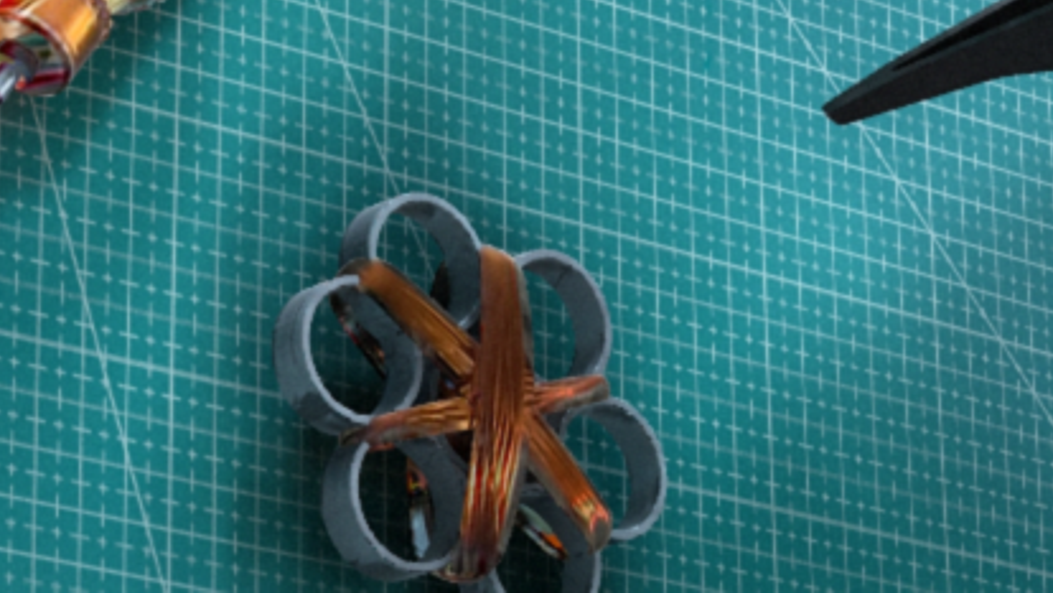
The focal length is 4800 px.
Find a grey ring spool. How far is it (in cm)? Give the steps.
Position in the image: (527, 479)
Edges: (396, 196), (509, 536)
Size in the image = sqrt((509 - 396)^2 + (536 - 196)^2) = 358 px
Real size: about 6.8 cm
Distance = focal length * real size / size in the image = 4800 * 6.8 / 358 = 91.2 cm
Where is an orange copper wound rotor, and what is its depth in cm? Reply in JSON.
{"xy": [62, 1], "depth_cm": 85.7}
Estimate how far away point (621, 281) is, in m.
0.96
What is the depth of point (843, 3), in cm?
102.9
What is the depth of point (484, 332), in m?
0.90
